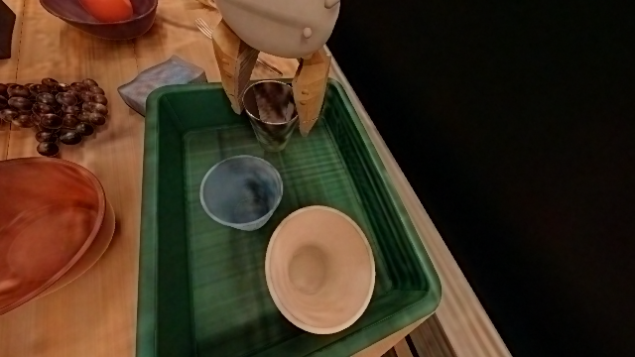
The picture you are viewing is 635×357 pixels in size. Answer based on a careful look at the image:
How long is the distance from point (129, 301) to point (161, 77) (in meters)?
0.311

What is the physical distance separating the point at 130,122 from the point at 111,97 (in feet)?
0.203

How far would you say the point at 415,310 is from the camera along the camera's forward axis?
19.1 cm

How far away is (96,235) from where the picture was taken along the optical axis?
0.188 meters

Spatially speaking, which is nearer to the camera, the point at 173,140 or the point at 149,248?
the point at 149,248

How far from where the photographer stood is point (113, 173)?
0.273 meters

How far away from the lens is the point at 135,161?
0.938 feet

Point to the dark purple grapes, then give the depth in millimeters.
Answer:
[74,93], 299 millimeters

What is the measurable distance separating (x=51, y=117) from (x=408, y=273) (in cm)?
48.2

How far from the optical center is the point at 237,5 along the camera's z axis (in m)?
0.135

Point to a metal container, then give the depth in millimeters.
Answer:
[267, 115], 293 millimeters

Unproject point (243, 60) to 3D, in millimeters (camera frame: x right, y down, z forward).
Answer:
(-67, -107, 186)

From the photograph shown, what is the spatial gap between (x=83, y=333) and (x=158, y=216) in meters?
0.142

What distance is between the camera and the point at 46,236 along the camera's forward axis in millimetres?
225

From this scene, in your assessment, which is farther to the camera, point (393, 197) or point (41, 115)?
point (41, 115)

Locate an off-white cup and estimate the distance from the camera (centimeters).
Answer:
[305,260], 26.1 centimeters

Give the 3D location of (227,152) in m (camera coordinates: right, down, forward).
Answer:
(-0.138, -0.040, 0.314)

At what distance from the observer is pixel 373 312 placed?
20.9 cm

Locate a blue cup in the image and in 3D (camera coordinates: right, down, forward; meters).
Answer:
(245, 193), at (-0.097, 0.021, 0.275)

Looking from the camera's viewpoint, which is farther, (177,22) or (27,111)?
(177,22)

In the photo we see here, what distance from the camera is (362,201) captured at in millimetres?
308
